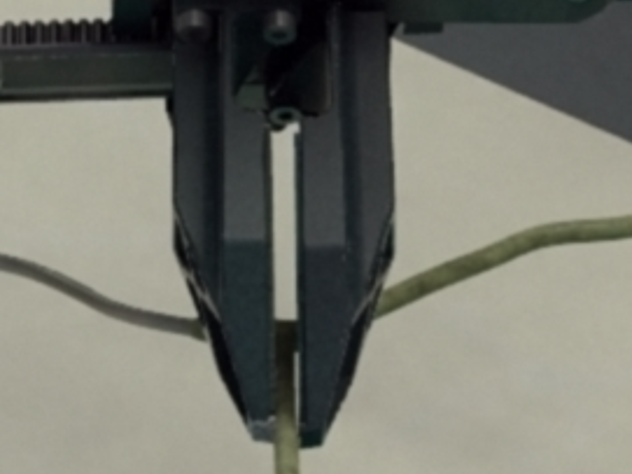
what's the real distance point [556, 435] to point [336, 279] Answer: approx. 206 mm
need distance point [418, 248] to point [385, 265] Answer: approx. 222 mm
Tell me the distance between point [283, 75] and point [33, 353]. Answer: approx. 203 mm
